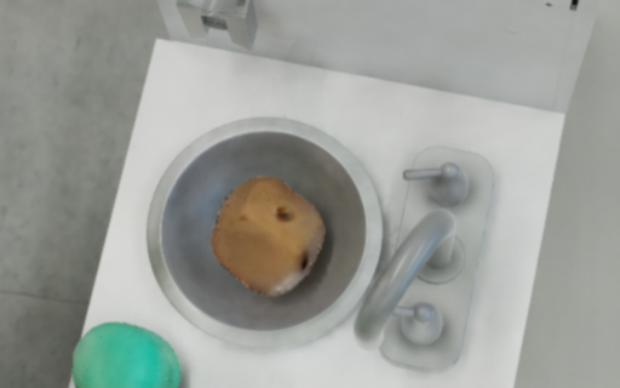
Operator: If I'm looking through this camera, how far away is the brown plushie seen at [276, 234]? Reply in plain English.
Robot: Seen from the camera, the brown plushie seen at [276, 234] lies at a depth of 1.27 metres.
Operator: Which lies at a shorter distance from the camera: the spot at pixel [98, 57] or the tap knob seen at [423, 326]? Reply in plain English.
Robot: Between the spot at pixel [98, 57] and the tap knob seen at [423, 326], the one that comes first in depth is the tap knob seen at [423, 326].
Operator: Give me the depth of the tap spout seen at [432, 237]. Reply in plain English.
Robot: The tap spout seen at [432, 237] has a depth from the camera of 1.12 metres.
Operator: Depth estimate for the spot at pixel [395, 164], please. Reply in plain English.
Robot: The spot at pixel [395, 164] sits 1.30 metres from the camera.
Operator: Guess how far the spot at pixel [386, 123] is from the lens. Reply in plain English.
Robot: The spot at pixel [386, 123] has a depth from the camera of 1.30 metres.
Operator: From the camera, how far is the spot at pixel [567, 170]? Reply in plain English.
Robot: The spot at pixel [567, 170] lies at roughly 1.75 metres from the camera.
Operator: Compute the depth of the spot at pixel [419, 91] in camera coordinates. Reply in plain English.
Robot: The camera depth at the spot at pixel [419, 91] is 1.31 metres.
